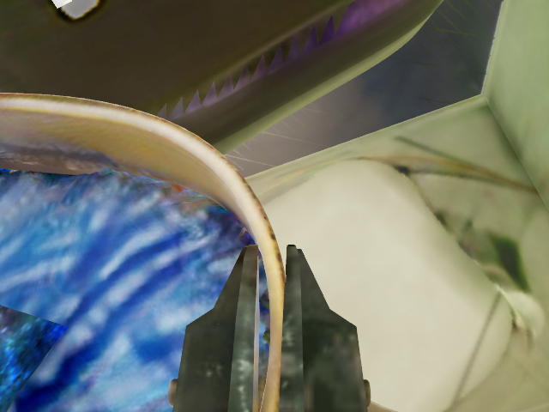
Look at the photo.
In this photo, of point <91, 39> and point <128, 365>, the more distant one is point <91, 39>.
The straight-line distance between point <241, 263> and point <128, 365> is 4.4 centimetres.
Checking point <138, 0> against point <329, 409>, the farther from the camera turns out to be point <138, 0>.
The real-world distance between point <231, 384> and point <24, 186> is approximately 12.7 centimetres.
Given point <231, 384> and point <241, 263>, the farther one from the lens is point <241, 263>.
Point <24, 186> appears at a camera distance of 19.1 centimetres.
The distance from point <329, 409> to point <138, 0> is 24.8 centimetres.
